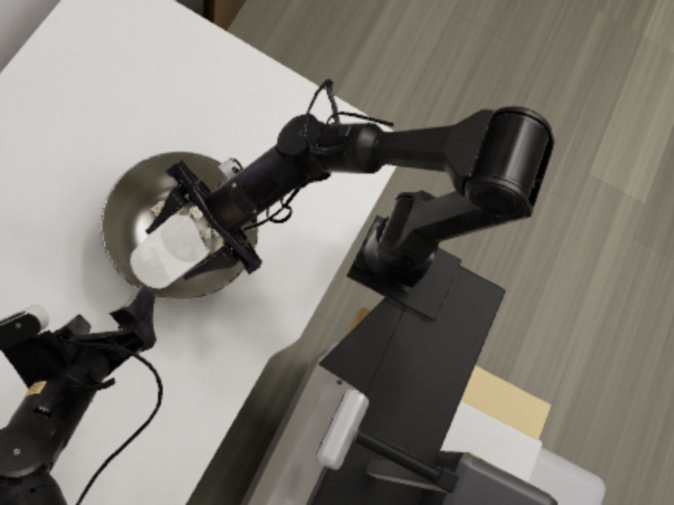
lens-to-translucent plastic measuring cup located at x=151, y=261 distance - 87.9 cm
camera proximity pixel x=2, y=84 vs pixel x=6, y=324 - Pixel x=6, y=324
camera range to pixel x=10, y=195 - 106.9 cm
closer to viewer pixel x=34, y=290 vs pixel x=450, y=85 - Pixel x=34, y=290
depth at pixel x=275, y=273 - 111.3 cm
